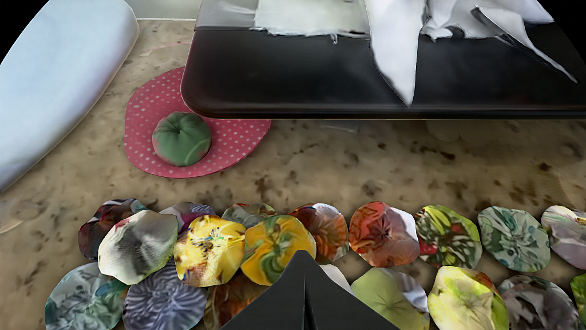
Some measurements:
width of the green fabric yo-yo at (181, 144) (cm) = 3
